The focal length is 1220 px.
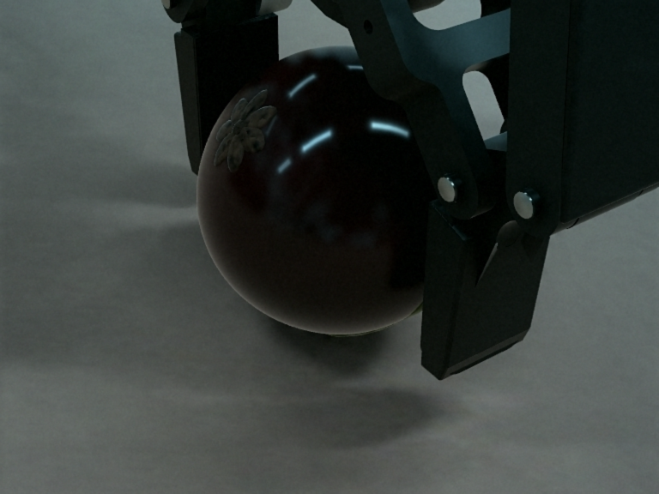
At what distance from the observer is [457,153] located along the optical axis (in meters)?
0.202

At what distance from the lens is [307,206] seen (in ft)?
0.743

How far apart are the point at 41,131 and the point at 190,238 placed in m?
0.057

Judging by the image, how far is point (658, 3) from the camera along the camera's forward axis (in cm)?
17.7

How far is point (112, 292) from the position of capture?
26.6 cm

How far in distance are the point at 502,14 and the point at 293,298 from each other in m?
0.068

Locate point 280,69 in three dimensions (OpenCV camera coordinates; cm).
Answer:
(-1.0, -3.6, 24.4)

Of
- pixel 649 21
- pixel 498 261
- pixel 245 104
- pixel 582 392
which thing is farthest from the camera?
pixel 582 392

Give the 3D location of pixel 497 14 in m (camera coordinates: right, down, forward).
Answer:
(0.029, -0.040, 0.208)

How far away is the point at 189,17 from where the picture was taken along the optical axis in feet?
0.888

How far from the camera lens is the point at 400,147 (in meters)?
0.229

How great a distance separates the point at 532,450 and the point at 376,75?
0.090 m

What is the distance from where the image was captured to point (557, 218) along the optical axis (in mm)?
187

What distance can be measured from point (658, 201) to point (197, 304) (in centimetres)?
14.3

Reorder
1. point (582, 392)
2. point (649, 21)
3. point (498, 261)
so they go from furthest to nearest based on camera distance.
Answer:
point (582, 392)
point (498, 261)
point (649, 21)

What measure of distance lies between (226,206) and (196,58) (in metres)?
0.052

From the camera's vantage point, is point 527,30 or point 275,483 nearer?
point 527,30

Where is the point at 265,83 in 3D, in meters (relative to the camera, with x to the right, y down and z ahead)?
(-0.013, -0.033, 0.242)

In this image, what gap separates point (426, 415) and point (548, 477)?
28 millimetres

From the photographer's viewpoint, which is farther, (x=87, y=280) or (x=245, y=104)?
(x=87, y=280)

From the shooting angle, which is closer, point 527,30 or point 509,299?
point 527,30

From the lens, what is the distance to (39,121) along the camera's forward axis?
318 millimetres

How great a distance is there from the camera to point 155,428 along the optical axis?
0.236 m
